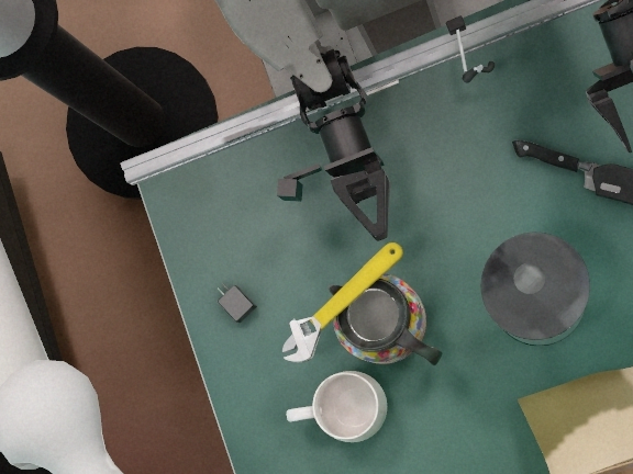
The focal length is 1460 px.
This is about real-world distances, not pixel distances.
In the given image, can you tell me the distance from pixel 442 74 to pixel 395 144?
0.116 metres

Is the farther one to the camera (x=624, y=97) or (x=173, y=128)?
(x=173, y=128)

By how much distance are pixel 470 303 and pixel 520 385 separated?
127 mm

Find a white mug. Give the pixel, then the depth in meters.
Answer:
[358, 398], 1.948 meters

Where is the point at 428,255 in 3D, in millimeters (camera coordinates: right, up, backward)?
(150, -24, -1964)

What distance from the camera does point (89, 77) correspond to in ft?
7.831

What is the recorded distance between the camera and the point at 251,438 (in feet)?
6.472

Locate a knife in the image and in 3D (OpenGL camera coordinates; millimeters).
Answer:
(601, 178), at (378, 78, -1927)

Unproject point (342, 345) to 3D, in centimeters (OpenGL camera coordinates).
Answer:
(3.5, -14.6, -196.8)

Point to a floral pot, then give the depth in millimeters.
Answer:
(377,333), 1952 millimeters

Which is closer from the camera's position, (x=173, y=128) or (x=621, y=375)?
(x=621, y=375)

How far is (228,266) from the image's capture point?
2.010 m

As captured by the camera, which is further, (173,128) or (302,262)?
(173,128)

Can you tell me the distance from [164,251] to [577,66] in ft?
2.035

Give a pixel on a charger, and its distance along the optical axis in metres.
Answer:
(234,304), 1.975 metres

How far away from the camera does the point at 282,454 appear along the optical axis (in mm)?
1962

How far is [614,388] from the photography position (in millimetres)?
1830

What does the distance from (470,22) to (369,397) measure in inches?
20.89

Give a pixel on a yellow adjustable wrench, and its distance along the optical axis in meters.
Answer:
(303, 340), 1.833 meters

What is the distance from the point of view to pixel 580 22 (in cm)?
196.9

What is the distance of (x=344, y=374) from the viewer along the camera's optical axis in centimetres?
187.6

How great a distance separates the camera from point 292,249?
1.997 meters
